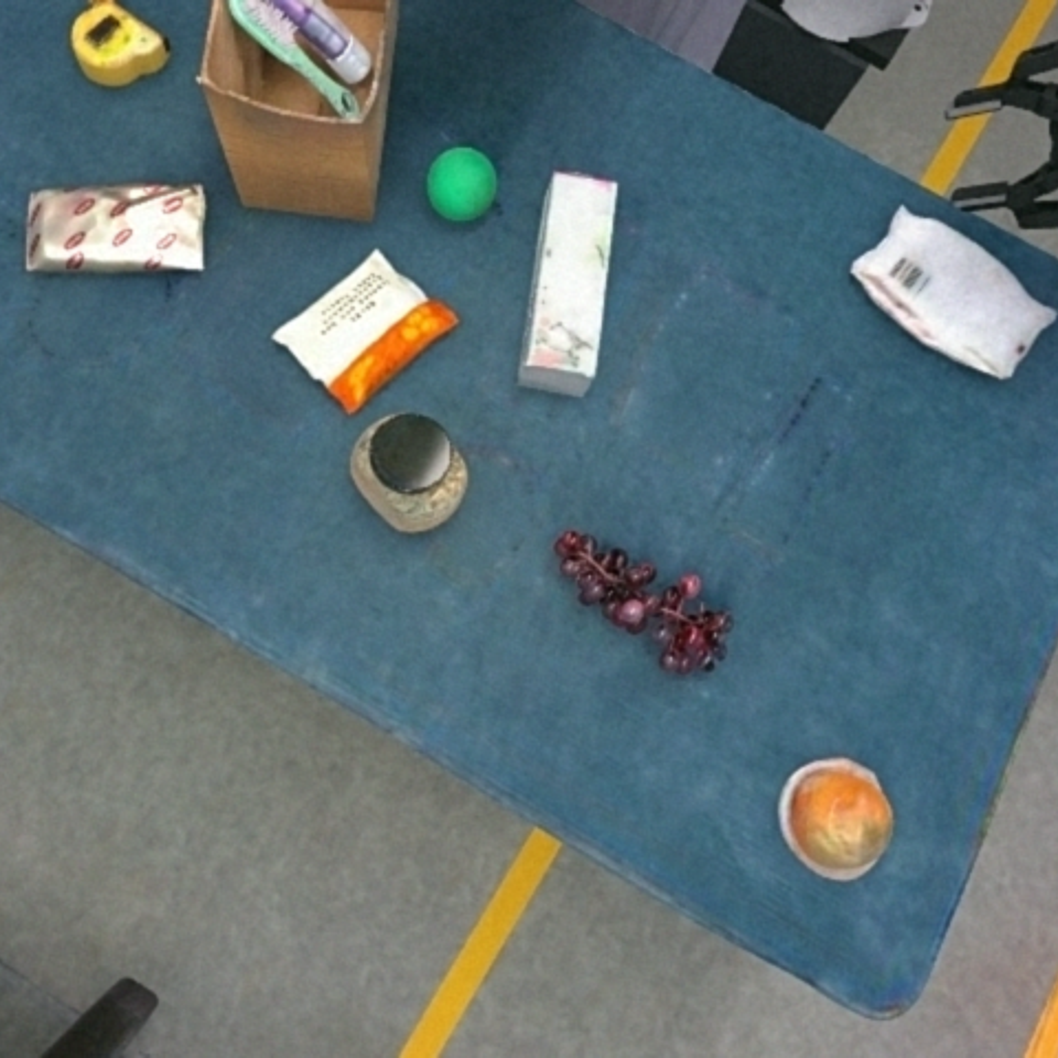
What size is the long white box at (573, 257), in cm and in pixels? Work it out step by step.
Real size ≈ 20.1 cm
Edge pixels: (553, 392), (586, 174)
Size in pixels = √((586 - 553)² + (392 - 174)²) = 220 px
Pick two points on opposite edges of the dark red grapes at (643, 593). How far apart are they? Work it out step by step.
Real size ≈ 16.8 cm
Edge pixels: (566, 531), (723, 658)
Size in pixels = √((723 - 566)² + (658 - 531)²) = 202 px
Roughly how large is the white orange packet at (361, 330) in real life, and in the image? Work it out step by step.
Real size ≈ 12.7 cm
Edge pixels: (311, 374), (415, 284)
Size in pixels = √((415 - 311)² + (374 - 284)²) = 138 px
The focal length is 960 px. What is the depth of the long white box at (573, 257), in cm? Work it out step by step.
Distance = focal length · real size / size in pixels = 960 · 20.1 / 220 = 87.7 cm
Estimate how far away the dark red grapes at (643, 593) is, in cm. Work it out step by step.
Distance = focal length · real size / size in pixels = 960 · 16.8 / 202 = 79.8 cm
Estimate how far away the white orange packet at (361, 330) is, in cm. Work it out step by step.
Distance = focal length · real size / size in pixels = 960 · 12.7 / 138 = 88.3 cm
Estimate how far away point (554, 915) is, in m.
1.469
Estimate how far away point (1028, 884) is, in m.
1.518
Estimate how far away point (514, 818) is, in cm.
149.9
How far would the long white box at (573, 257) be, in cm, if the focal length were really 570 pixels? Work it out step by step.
Distance = focal length · real size / size in pixels = 570 · 20.1 / 220 = 52.1 cm
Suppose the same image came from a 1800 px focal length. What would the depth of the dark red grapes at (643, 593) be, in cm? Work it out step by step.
Distance = focal length · real size / size in pixels = 1800 · 16.8 / 202 = 149.7 cm
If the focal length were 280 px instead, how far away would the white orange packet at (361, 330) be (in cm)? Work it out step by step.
Distance = focal length · real size / size in pixels = 280 · 12.7 / 138 = 25.8 cm
